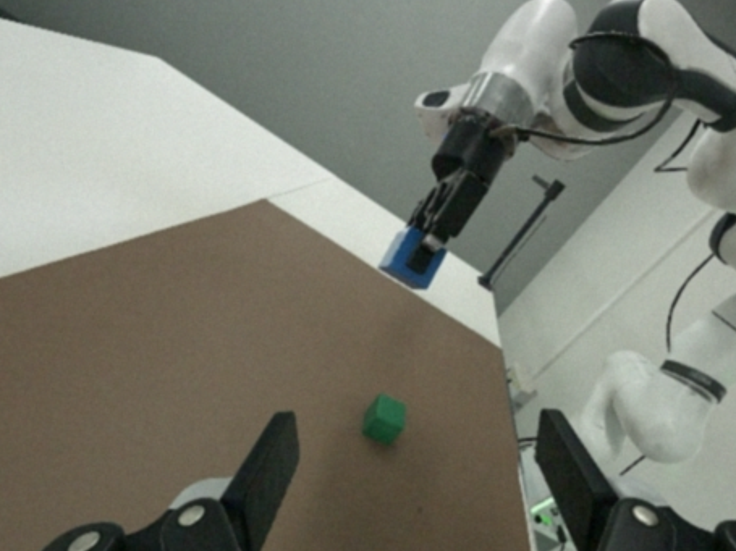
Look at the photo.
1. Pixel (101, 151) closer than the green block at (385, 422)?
No.
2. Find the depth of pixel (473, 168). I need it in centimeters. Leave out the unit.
35.8
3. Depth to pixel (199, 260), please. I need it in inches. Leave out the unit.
26.7
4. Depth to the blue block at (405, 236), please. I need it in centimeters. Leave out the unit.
35.5
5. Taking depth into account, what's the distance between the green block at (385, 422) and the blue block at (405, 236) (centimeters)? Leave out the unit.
29.7
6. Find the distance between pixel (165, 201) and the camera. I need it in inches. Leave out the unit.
30.8
